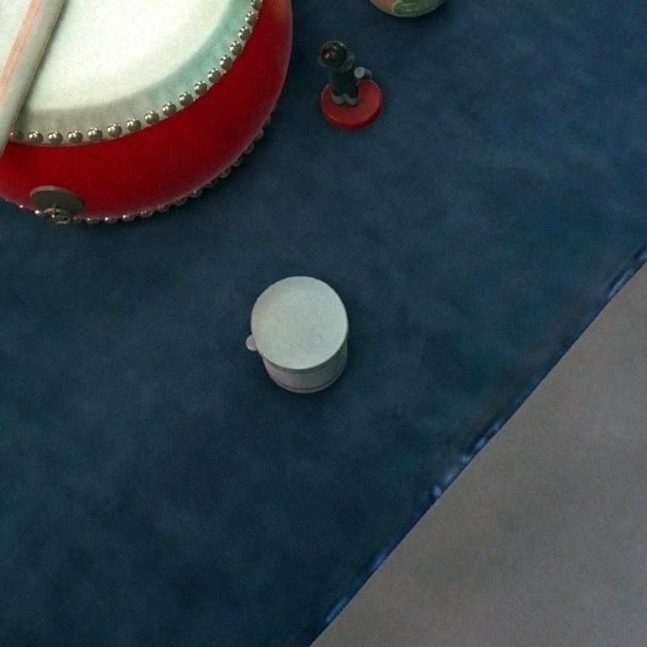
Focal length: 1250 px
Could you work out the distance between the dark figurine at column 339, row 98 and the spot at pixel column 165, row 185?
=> 141 mm.
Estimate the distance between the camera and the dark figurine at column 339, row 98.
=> 809 mm.
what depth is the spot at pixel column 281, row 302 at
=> 719 mm.
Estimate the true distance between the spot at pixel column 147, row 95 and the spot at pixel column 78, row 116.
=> 39 mm.
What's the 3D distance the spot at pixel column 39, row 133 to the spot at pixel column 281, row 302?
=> 166 mm.
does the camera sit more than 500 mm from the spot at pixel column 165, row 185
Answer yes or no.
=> Yes.
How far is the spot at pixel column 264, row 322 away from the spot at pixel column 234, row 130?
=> 117 mm.
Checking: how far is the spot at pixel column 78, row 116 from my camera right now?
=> 691 mm.
